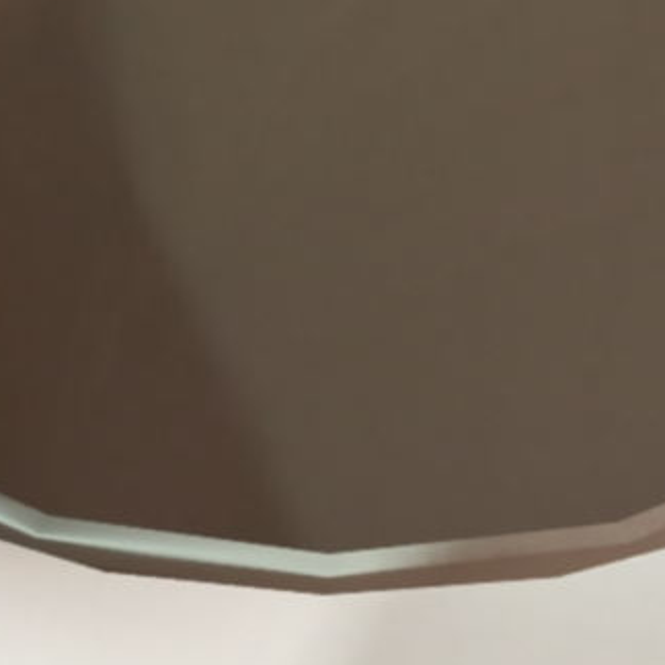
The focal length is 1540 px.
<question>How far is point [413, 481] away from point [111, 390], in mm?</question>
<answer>17 mm</answer>
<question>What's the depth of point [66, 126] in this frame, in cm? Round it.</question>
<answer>6 cm</answer>
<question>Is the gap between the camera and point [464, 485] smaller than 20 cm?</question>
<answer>yes</answer>
